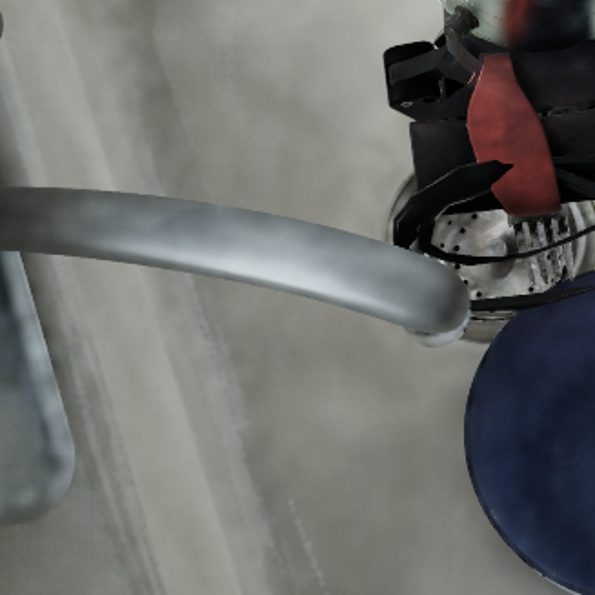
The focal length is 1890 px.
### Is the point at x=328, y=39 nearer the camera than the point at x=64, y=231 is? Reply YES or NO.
NO.

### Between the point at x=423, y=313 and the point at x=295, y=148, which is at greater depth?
point at x=295, y=148

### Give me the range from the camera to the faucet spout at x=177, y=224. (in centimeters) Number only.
66.7

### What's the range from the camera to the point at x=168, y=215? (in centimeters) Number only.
67.2

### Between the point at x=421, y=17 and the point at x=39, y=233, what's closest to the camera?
point at x=39, y=233

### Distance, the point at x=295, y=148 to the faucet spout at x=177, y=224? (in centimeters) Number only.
36.9

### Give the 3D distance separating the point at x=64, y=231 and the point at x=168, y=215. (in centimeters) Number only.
5.0

